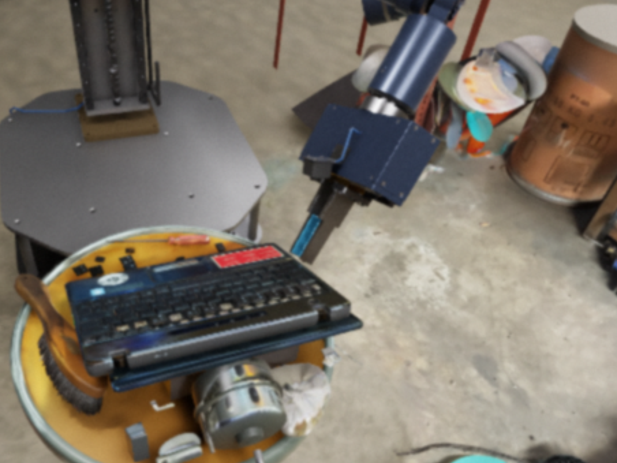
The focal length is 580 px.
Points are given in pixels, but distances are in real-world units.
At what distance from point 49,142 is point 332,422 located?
0.876 meters

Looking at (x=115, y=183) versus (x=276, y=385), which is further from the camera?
(x=115, y=183)

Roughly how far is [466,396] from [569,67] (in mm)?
1014

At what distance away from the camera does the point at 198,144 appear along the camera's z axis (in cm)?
128.7

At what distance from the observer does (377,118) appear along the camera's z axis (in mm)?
623

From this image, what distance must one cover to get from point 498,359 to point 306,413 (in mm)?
1007

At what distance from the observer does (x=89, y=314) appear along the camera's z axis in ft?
1.988

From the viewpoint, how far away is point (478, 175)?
2088 millimetres

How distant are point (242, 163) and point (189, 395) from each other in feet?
2.293

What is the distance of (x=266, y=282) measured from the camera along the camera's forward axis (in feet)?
2.248

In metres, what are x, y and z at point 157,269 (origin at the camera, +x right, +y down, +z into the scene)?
(-0.199, 0.050, 0.731)

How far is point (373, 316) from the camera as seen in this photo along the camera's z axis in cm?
153.2

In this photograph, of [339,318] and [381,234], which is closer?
[339,318]

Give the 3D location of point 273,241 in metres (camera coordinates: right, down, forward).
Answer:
(-0.111, 0.031, 1.695)

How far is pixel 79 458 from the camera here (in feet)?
1.813

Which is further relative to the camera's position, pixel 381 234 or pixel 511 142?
pixel 511 142

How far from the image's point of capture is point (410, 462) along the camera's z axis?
1234 millimetres
